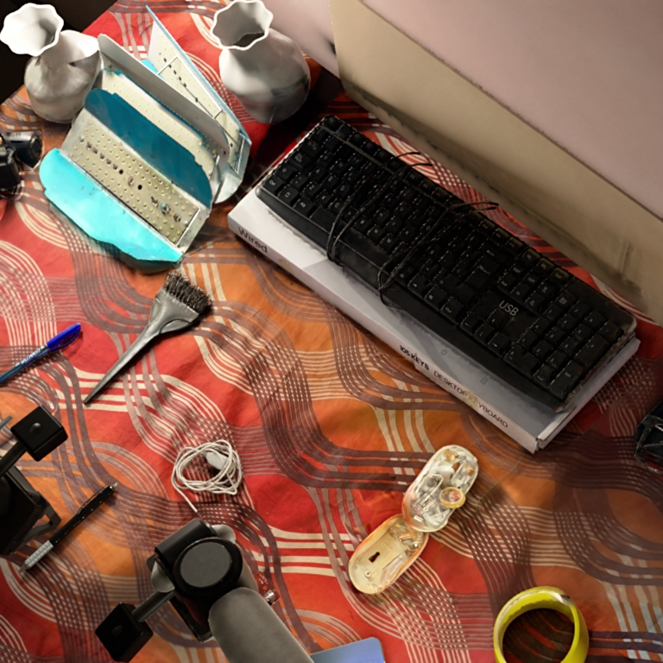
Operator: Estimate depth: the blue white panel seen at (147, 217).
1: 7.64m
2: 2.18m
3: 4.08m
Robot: 2
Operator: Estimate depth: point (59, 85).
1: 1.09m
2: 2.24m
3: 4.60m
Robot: 2
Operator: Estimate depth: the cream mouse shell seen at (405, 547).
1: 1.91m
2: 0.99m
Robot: 1
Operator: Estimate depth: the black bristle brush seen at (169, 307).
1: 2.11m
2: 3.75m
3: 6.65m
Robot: 1
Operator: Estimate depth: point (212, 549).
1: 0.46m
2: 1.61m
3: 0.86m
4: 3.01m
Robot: 2
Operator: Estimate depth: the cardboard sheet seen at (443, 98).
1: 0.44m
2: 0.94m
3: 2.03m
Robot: 3
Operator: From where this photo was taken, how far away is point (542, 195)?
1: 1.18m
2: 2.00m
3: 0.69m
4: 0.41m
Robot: 2
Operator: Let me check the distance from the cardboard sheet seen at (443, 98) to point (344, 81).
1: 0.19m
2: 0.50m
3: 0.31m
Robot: 1
